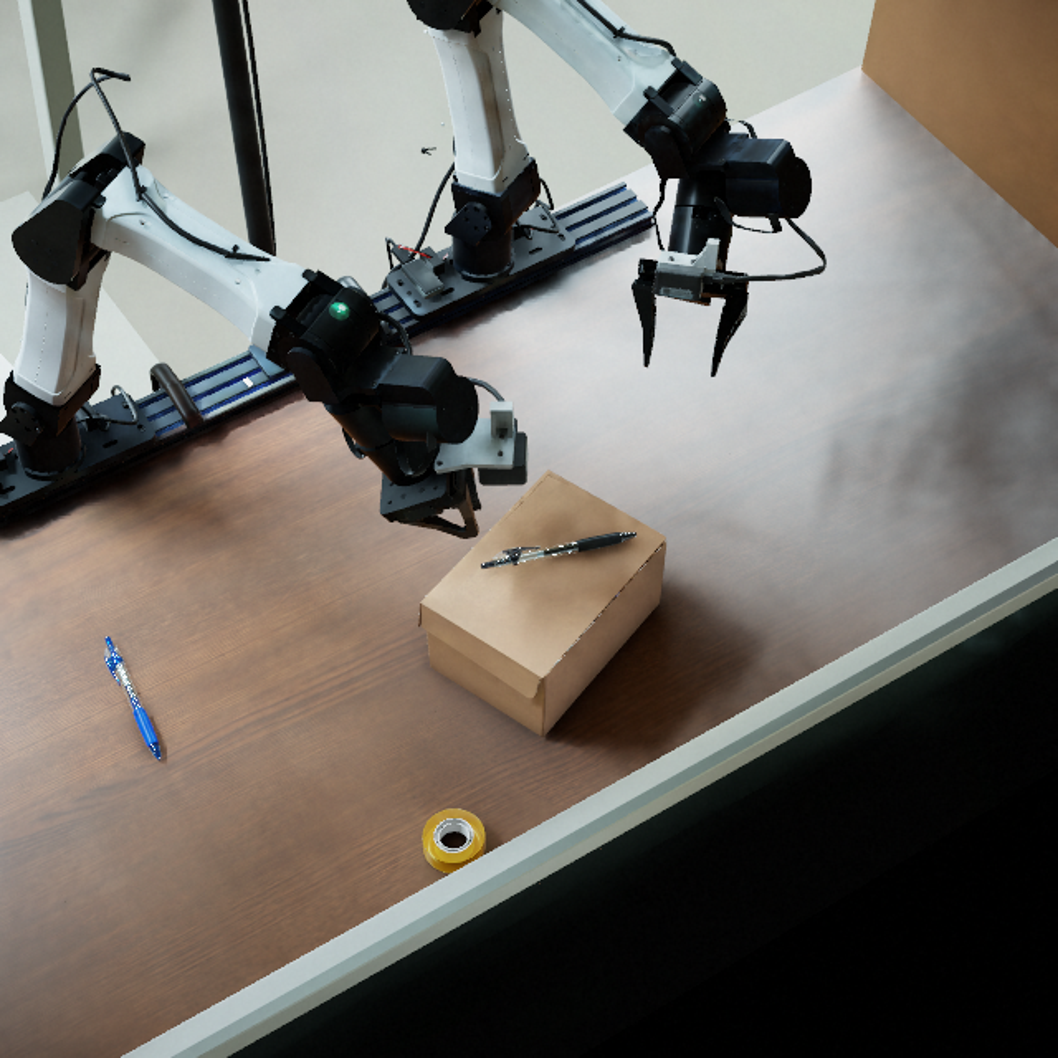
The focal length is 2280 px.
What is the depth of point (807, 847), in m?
1.600
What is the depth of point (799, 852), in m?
1.597
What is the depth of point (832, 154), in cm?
255.5
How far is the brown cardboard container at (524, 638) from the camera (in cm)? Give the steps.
Real size ≈ 21.8 cm
Edges: (465, 689), (619, 510)
Size in pixels = √((619 − 465)² + (689 − 510)²) = 236 px
Depth = focal length × real size / size in pixels = 2280 × 21.8 / 236 = 210.6 cm
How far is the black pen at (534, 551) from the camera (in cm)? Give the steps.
Real size ≈ 14.2 cm
Edges: (481, 563), (631, 532)
Size in pixels = √((631 − 481)² + (563 − 532)²) = 153 px
Depth = focal length × real size / size in pixels = 2280 × 14.2 / 153 = 211.6 cm
